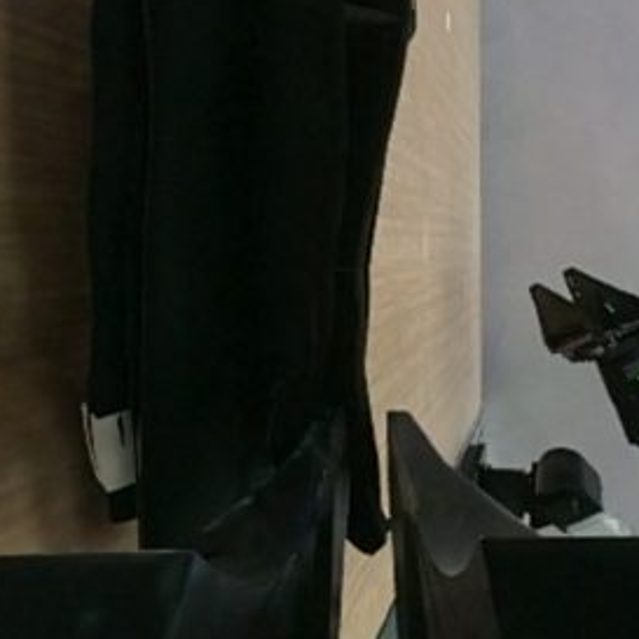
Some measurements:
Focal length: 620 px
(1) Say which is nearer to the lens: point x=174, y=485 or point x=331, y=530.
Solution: point x=331, y=530
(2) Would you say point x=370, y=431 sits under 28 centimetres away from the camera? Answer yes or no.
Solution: Yes
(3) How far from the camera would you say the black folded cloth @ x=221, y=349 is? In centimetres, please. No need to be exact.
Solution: 15
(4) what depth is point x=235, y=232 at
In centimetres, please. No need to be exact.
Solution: 15
